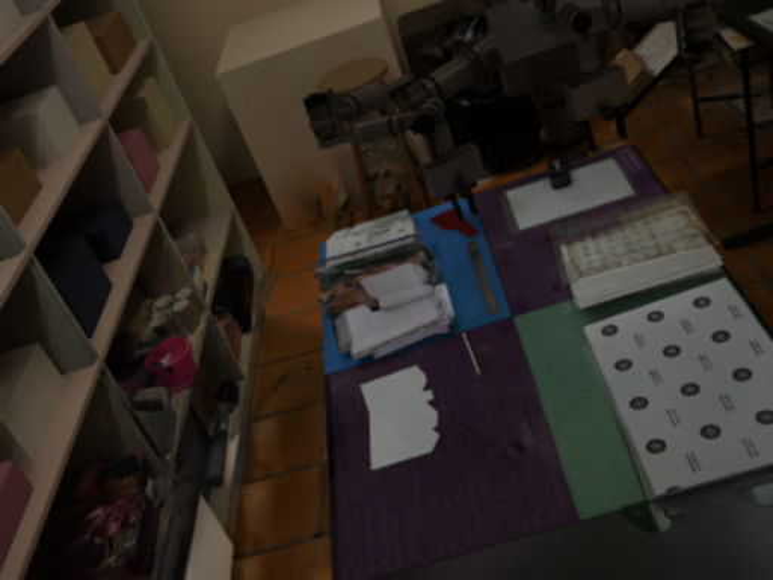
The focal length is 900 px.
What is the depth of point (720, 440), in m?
1.535
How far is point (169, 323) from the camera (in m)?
2.999
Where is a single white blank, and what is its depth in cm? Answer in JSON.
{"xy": [405, 414], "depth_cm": 185.9}
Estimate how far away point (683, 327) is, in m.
1.788
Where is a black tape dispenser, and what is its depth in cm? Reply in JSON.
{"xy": [560, 166], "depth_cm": 242.4}
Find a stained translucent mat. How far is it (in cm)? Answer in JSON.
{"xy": [645, 243], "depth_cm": 199.8}
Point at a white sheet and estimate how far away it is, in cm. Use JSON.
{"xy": [589, 194], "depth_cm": 231.7}
